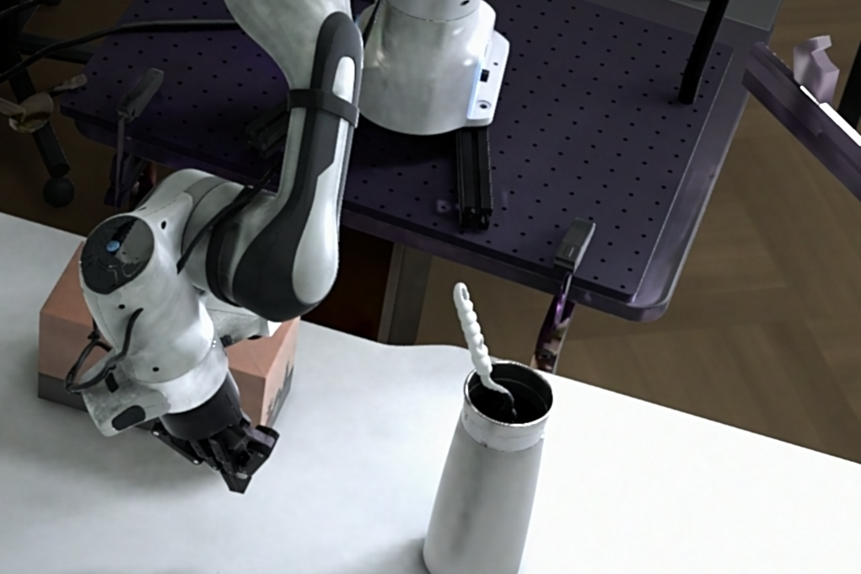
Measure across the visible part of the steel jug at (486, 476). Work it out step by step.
Physical size ≈ 8.9 cm
Endpoints: (443, 466), (536, 488)
Size in the image = √((536 − 443)² + (488 − 466)²) = 96 px
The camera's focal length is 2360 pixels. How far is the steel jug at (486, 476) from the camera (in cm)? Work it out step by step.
Distance from the camera = focal length × physical size ÷ size in the image = 2360 × 8.9 ÷ 96 = 218.8 cm
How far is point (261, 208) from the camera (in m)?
1.973
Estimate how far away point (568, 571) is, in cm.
231.8
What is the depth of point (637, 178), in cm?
261.7
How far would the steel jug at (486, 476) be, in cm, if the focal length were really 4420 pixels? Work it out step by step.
Distance from the camera = focal length × physical size ÷ size in the image = 4420 × 8.9 ÷ 96 = 409.8 cm
